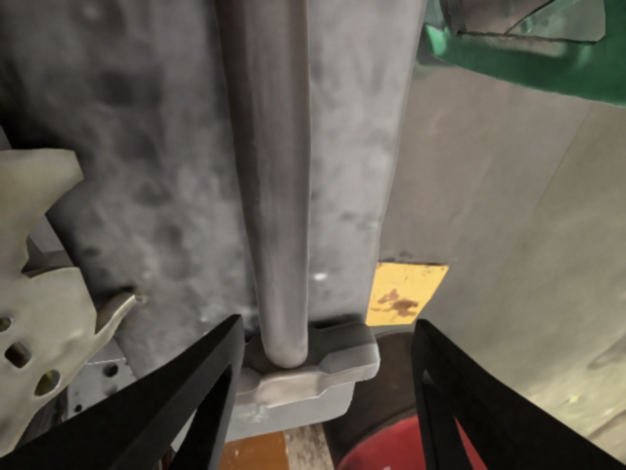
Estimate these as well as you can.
Operator: Is the gripper lined up with the sledgehammer at (250, 57) to within 3.9cm? Yes or no?
Robot: no
Operator: left/right distance from the fingertips to the spot at pixel (209, 247)
Robot: Around 6.5cm left.
Operator: What advance is still needed to bring the fingertips level with the sledgehammer at (250, 57)?
Robot: Approx. 4.6cm.
Operator: How far to the side of the end effector does the spot at pixel (207, 41) lie?
Robot: 4.8cm left, more or less.
Operator: If the gripper moves 3.3cm in the direction it points, is it still short of the spot at pixel (292, 241), or not? Yes or no?
Robot: yes
Operator: How far across, left or right, is the spot at pixel (292, 241) from the jaws?
Robot: It comes to 1.7cm left.
